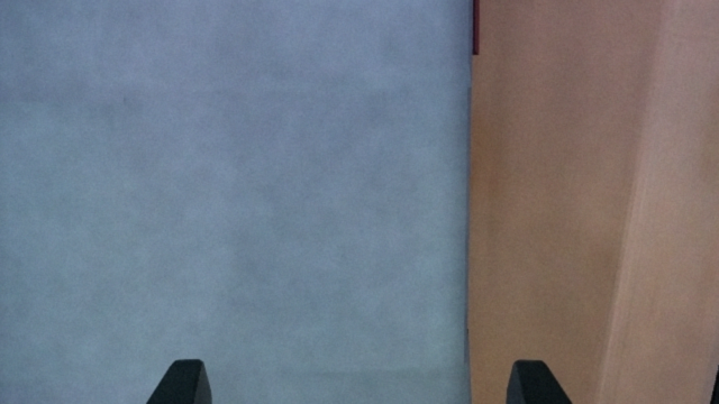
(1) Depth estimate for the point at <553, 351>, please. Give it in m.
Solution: Maybe 0.289 meters.
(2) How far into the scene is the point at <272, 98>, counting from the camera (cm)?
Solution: Approximately 16.5 centimeters.
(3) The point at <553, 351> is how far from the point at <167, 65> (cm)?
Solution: That's roughly 19.0 centimeters.
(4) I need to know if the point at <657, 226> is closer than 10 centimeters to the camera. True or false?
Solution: False
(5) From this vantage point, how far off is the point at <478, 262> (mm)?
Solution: I'd say 281 millimeters.
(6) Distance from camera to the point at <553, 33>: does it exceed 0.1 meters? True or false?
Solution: True
